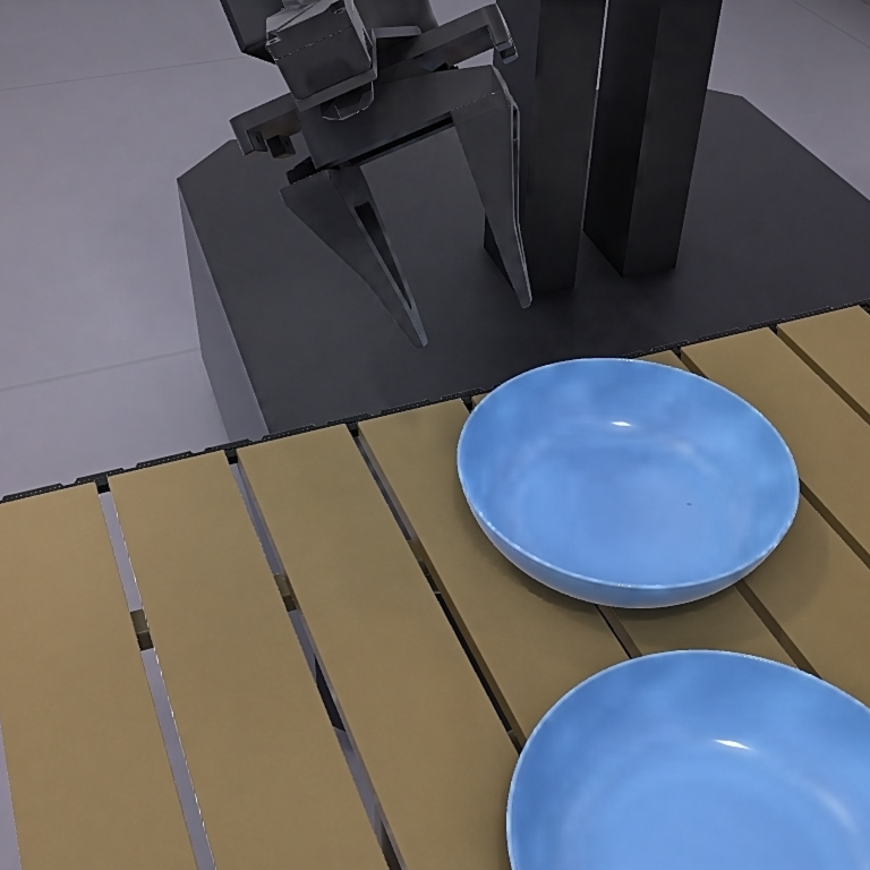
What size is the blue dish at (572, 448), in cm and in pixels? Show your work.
Real size ~ 13.4 cm
Opposite edges: (457, 462), (797, 504)
Size in the image = sqrt((797 - 457)**2 + (504 - 462)**2) = 343 px
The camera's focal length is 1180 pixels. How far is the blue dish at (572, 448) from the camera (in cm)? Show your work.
Depth = focal length * real size / size in the image = 1180 * 13.4 / 343 = 46.1 cm
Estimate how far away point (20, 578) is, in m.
0.452
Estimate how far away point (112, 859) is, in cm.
36.5
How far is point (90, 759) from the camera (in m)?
0.392
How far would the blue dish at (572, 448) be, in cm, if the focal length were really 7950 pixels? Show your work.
Depth = focal length * real size / size in the image = 7950 * 13.4 / 343 = 310.6 cm
